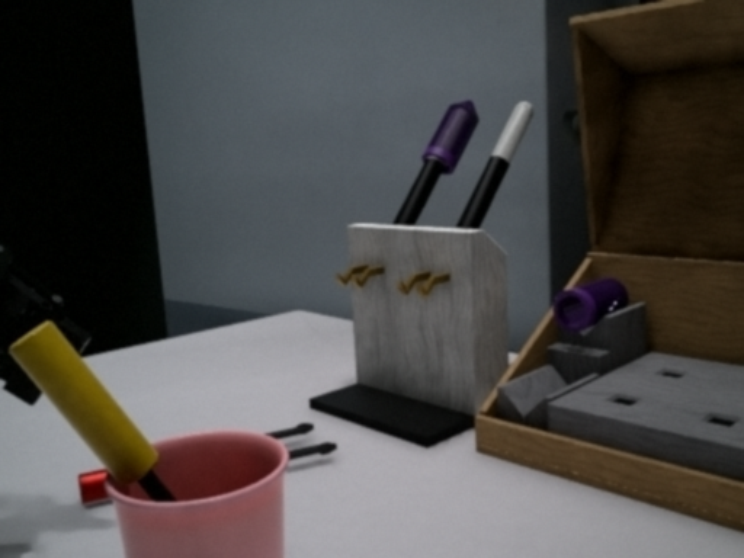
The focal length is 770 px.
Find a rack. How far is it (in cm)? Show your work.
Pixel: (433, 366)
Edges: (397, 438), (441, 228)
Size in the image = √((441 − 397)² + (438 − 228)²) = 215 px
Physical size ≈ 14.8 cm
Depth = focal length × physical size ÷ size in the image = 770 × 14.8 ÷ 215 = 53.0 cm
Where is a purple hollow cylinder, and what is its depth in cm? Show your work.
Pixel: (571, 317)
Edges: (584, 284), (597, 323)
Size in the image = √((597 − 584)² + (323 − 284)²) = 41 px
Physical size ≈ 2.7 cm
Depth = focal length × physical size ÷ size in the image = 770 × 2.7 ÷ 41 = 50.7 cm
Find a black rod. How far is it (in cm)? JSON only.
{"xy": [403, 215], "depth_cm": 59.9}
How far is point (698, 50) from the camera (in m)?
0.525
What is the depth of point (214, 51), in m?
1.153
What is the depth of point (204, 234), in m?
1.244
